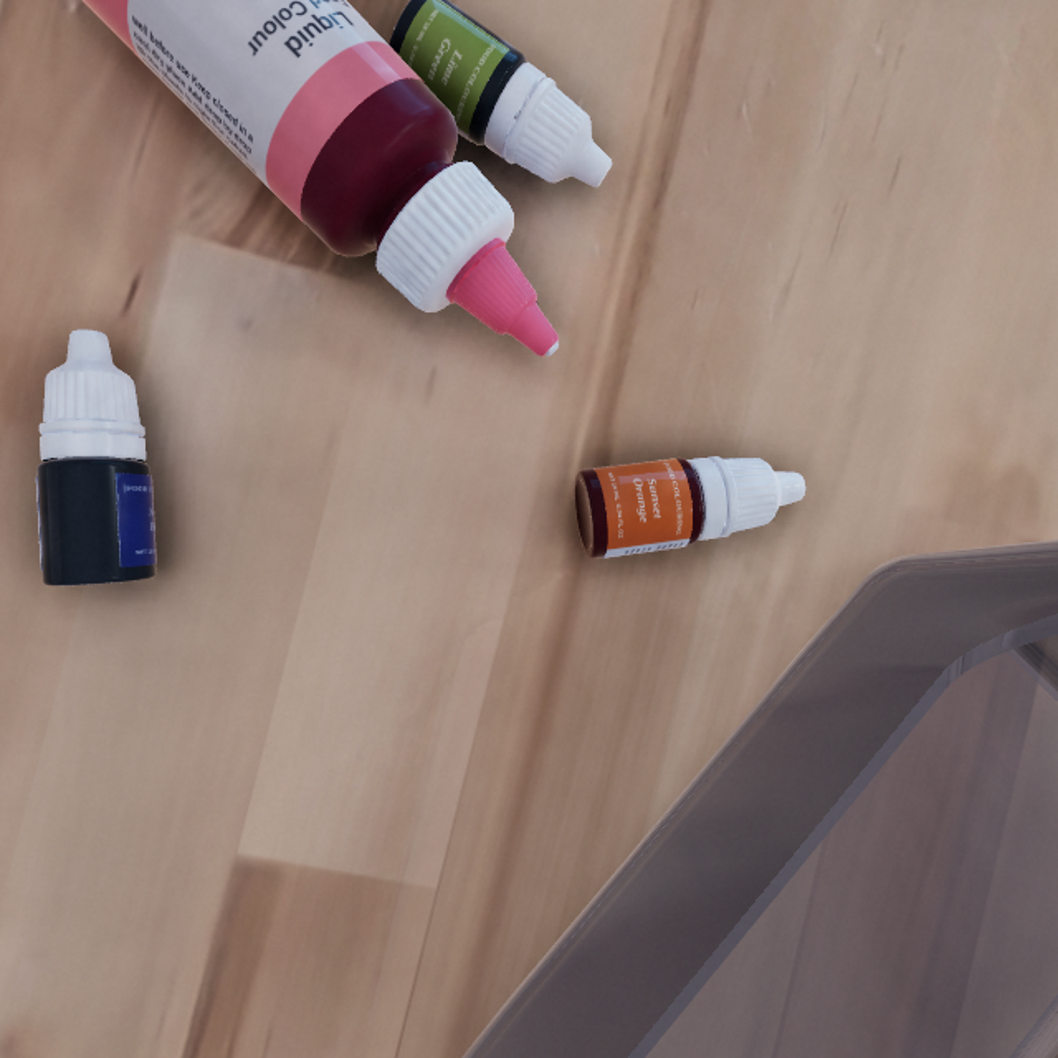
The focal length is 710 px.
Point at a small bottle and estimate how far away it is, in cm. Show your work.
Position in the image: (90, 548)
Opposite edges: (93, 458), (99, 583)
Size in the image = sqrt((99 - 93)^2 + (583 - 458)^2) = 125 px
True size: about 2.3 cm
Distance from the camera = focal length * true size / size in the image = 710 * 2.3 / 125 = 13.1 cm
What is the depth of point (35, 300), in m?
0.149
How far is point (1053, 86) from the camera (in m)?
0.176
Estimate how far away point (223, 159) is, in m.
0.153
